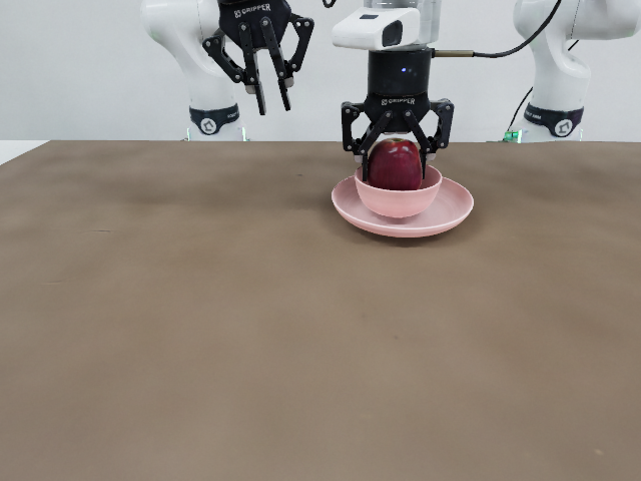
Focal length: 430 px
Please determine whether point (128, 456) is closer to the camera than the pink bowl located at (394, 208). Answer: Yes.
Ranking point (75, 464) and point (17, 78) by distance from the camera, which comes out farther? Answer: point (17, 78)
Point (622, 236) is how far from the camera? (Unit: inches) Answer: 22.0
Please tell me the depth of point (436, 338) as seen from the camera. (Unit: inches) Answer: 16.1
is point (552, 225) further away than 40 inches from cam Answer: No.
